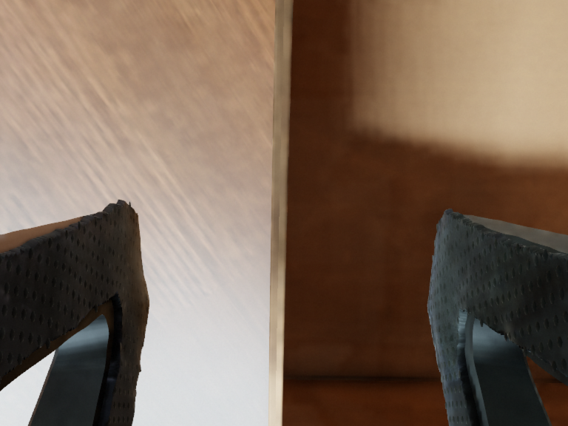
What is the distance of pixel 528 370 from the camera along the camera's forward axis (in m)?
0.063

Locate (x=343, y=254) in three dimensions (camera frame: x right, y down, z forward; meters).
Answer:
(0.017, 0.012, 0.173)

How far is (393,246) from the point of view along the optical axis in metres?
0.173

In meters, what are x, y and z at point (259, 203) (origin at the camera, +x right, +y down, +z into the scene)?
(-0.007, -0.003, 0.171)

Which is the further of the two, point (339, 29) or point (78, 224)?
point (339, 29)

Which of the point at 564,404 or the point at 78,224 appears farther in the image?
the point at 564,404

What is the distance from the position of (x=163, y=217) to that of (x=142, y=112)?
0.029 m

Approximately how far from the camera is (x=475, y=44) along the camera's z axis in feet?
0.510

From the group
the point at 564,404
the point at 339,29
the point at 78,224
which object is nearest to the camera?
the point at 78,224

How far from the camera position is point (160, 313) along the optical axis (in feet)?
0.594

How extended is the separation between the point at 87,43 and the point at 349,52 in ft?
0.218

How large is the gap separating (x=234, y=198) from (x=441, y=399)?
83mm

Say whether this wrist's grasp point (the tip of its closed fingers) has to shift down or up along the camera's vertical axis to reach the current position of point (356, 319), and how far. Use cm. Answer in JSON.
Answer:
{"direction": "down", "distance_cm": 2.5}

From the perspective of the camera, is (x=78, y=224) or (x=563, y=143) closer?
(x=78, y=224)

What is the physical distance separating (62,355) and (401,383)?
14.0 centimetres

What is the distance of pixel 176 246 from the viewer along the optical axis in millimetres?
174

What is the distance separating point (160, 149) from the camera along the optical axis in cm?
16.5

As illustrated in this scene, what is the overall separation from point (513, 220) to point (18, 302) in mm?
153

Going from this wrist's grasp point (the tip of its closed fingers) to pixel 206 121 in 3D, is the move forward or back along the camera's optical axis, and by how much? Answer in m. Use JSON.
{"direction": "forward", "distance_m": 0.086}

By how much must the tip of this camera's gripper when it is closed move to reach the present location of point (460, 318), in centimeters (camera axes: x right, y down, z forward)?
(1.8, 0.5, -1.2)

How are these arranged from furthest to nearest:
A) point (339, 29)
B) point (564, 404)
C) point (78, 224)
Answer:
point (564, 404), point (339, 29), point (78, 224)

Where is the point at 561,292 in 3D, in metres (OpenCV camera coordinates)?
(0.018, 0.005, 0.041)

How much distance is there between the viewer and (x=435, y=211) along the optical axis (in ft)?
0.557

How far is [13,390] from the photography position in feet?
0.618

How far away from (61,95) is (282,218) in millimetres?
117

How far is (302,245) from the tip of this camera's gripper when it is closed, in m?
0.095

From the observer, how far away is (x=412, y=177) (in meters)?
0.166
